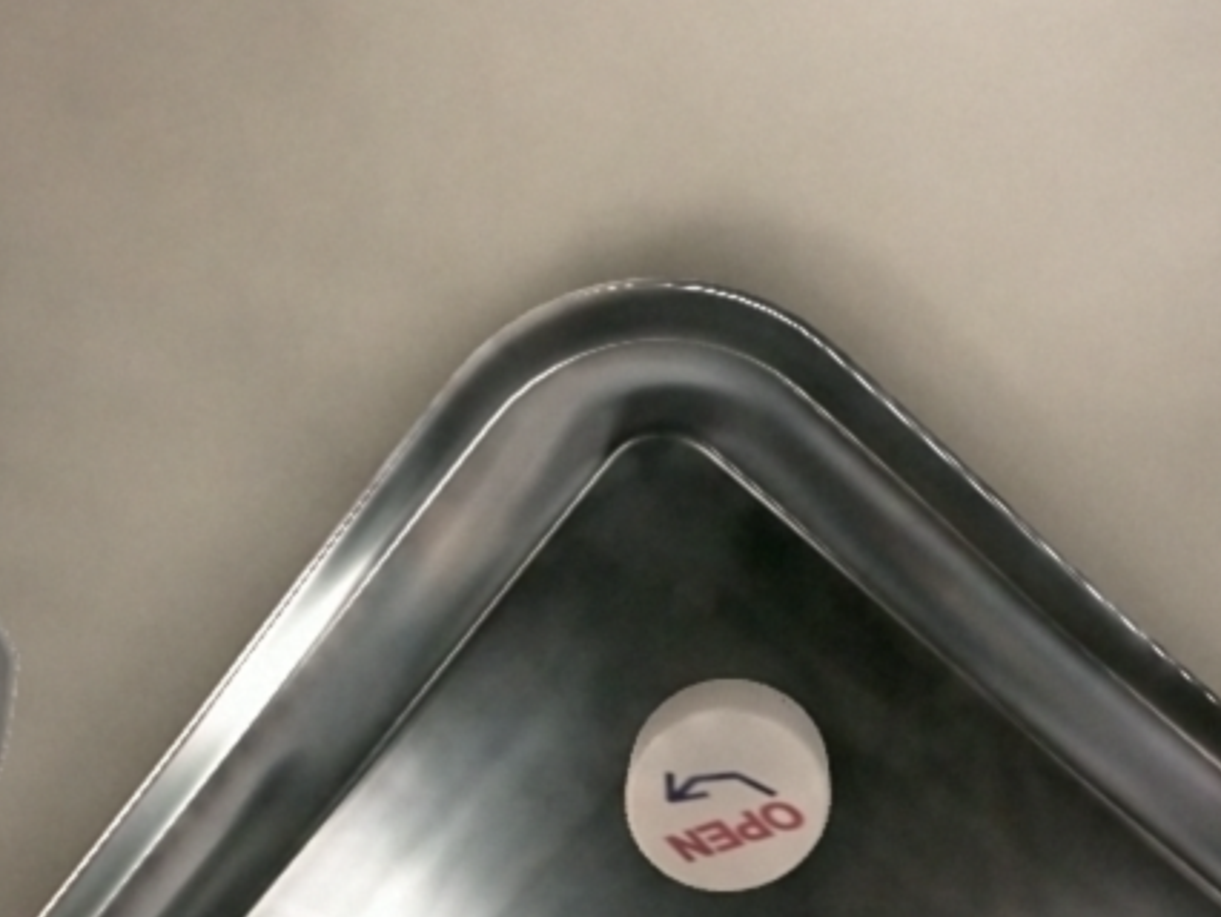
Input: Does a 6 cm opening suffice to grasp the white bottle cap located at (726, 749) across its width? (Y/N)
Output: Y
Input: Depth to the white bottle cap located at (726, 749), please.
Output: About 0.208 m.
